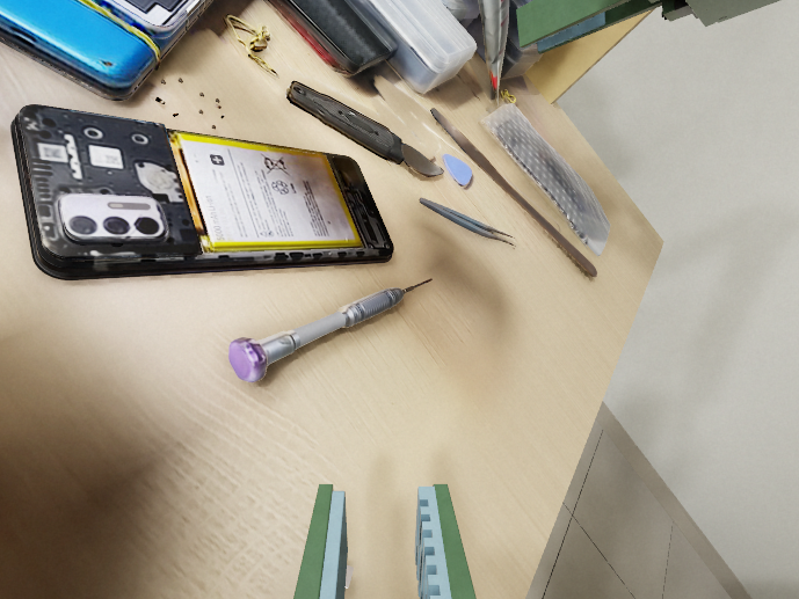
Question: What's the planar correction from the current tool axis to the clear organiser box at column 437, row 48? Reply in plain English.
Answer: In the gripper frame, pointing the fingers straight at the clear organiser box at column 437, row 48 calls for a shift of 4.7 cm right and 14.4 cm up.

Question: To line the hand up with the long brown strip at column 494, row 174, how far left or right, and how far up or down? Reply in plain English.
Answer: 10.3 cm right and 4.7 cm up in the end effector's frame.

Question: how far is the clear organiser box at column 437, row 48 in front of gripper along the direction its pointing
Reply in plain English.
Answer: About 32.2 cm along the axis.

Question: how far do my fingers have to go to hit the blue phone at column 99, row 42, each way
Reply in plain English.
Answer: Head 12.7 cm left, 12.4 cm up and 14.9 cm forward.

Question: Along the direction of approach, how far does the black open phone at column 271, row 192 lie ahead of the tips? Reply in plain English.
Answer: 14.0 cm forward.

